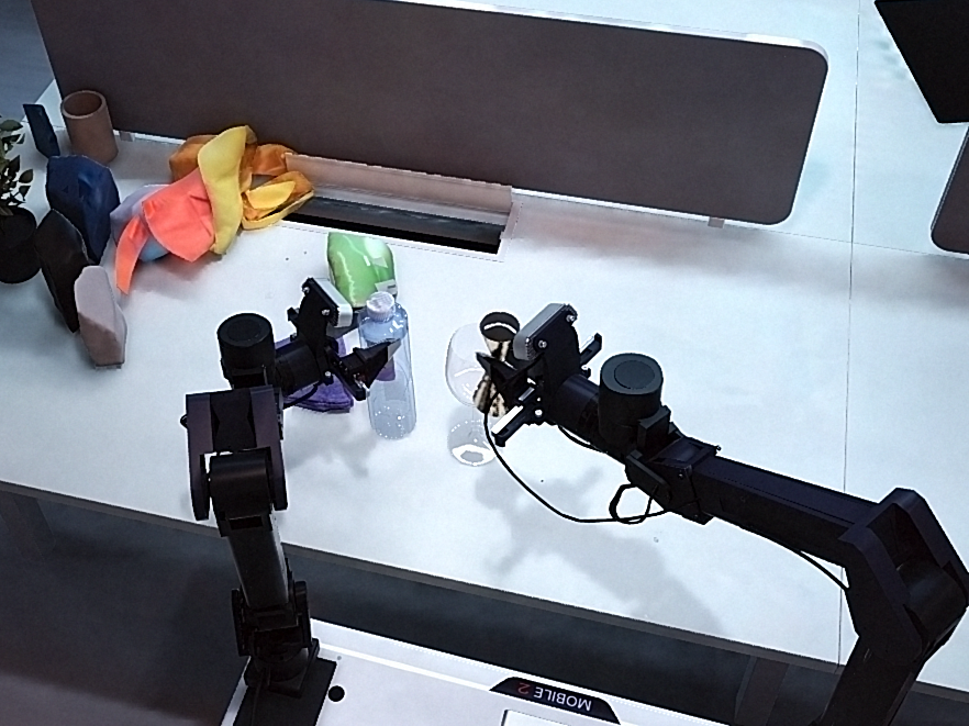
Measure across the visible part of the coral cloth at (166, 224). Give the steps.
True size ≈ 16.1 cm
Edge pixels: (116, 250), (210, 203)
Size in the image = √((210 - 116)² + (250 - 203)²) = 105 px
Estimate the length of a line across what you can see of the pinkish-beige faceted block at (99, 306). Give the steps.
True size ≈ 14.3 cm
Edge pixels: (91, 265), (111, 365)
Size in the image = √((111 - 91)² + (365 - 265)²) = 102 px
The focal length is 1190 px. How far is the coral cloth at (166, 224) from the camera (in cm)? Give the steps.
Distance from the camera = focal length · true size / size in the image = 1190 · 16.1 / 105 = 182.5 cm
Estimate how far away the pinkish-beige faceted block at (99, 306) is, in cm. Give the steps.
Distance from the camera = focal length · true size / size in the image = 1190 · 14.3 / 102 = 166.8 cm
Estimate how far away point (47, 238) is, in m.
1.677
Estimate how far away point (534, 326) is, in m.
1.187
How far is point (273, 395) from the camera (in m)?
1.104
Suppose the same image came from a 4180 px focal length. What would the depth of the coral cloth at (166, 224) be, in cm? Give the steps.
Distance from the camera = focal length · true size / size in the image = 4180 · 16.1 / 105 = 640.9 cm
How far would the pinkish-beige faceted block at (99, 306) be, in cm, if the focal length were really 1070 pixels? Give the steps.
Distance from the camera = focal length · true size / size in the image = 1070 · 14.3 / 102 = 150.0 cm
